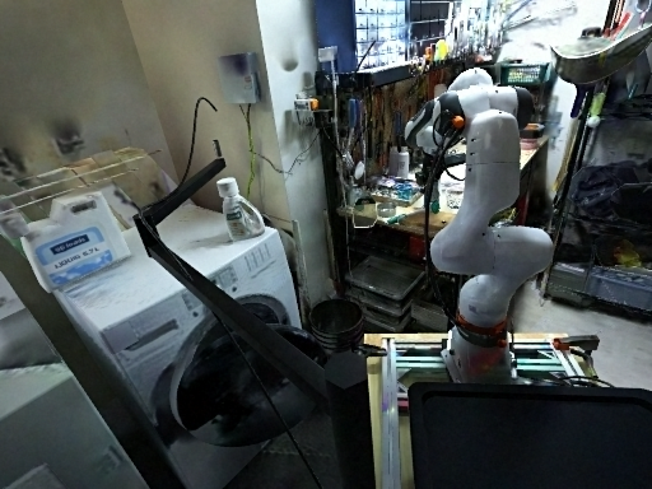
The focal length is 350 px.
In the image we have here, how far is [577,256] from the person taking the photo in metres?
2.213

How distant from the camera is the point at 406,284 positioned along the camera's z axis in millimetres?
1740

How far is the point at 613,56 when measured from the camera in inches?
61.24

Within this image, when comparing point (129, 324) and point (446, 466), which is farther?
point (129, 324)

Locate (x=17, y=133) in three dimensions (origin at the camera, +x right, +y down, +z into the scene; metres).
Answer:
(-1.223, -0.441, 1.405)

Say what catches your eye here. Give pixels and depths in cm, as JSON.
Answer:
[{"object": "small detergent bottle", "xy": [248, 229], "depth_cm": 133.3}, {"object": "hanging pentagonal packaging", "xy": [368, 210], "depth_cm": 152.1}, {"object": "hanging brush", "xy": [358, 173], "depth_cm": 144.1}, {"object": "large white jug", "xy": [49, 243], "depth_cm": 114.4}]

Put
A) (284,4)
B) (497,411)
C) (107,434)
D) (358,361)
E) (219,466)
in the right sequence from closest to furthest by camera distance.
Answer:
(358,361)
(497,411)
(107,434)
(284,4)
(219,466)

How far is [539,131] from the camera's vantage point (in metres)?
2.026

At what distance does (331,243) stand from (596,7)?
76.65 inches

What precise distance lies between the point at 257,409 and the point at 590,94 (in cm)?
201.7

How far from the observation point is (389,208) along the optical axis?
1.590 metres

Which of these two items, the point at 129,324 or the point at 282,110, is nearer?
the point at 129,324

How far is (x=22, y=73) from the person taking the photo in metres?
1.376

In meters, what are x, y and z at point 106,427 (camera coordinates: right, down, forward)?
(-0.654, 0.544, 1.057)

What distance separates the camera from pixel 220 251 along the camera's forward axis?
1299 mm

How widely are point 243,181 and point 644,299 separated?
2.260 meters

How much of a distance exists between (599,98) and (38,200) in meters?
2.386

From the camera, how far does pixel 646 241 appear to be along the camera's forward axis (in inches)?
80.66
